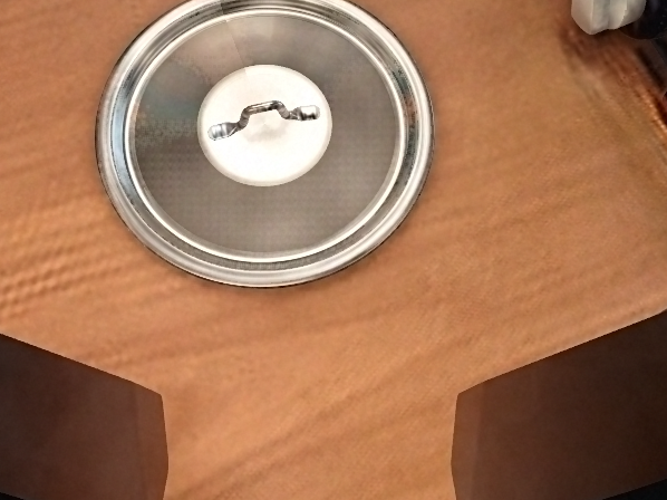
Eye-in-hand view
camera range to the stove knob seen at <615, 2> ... 28.5 centimeters.
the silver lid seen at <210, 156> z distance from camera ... 28.2 centimeters.
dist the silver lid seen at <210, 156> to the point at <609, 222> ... 11.7 centimeters.
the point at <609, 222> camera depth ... 28.2 centimeters.
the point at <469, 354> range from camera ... 26.8 centimeters.
